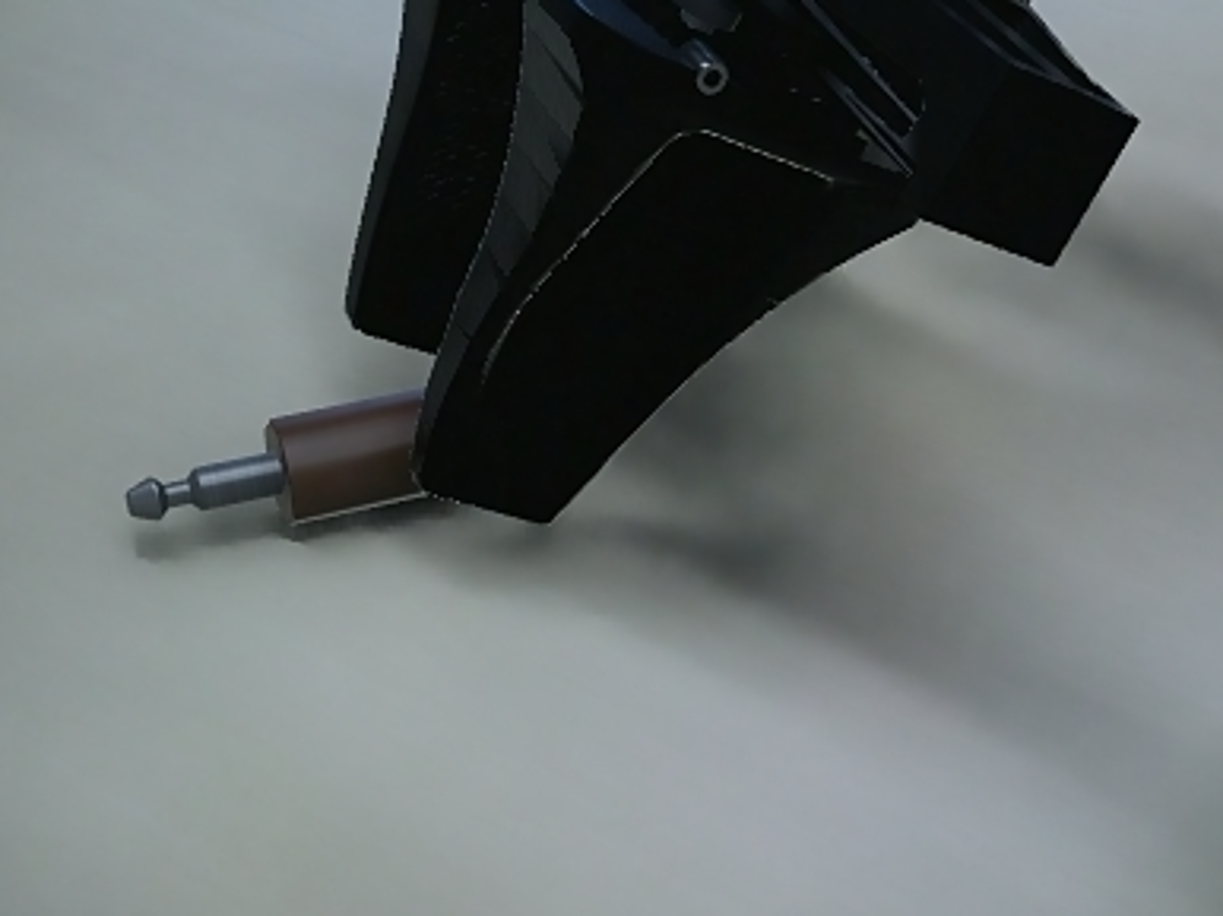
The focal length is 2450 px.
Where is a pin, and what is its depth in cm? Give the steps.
Location: (350, 467)
Endpoints: (269, 418), (290, 525)
Span in pixels = sqrt((290 - 269)^2 + (525 - 418)^2) = 109 px
Actual span: about 1.5 cm
Depth = focal length * actual span / span in pixels = 2450 * 1.5 / 109 = 33.7 cm
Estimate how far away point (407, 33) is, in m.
0.343
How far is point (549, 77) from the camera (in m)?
0.290
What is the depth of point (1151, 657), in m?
0.321
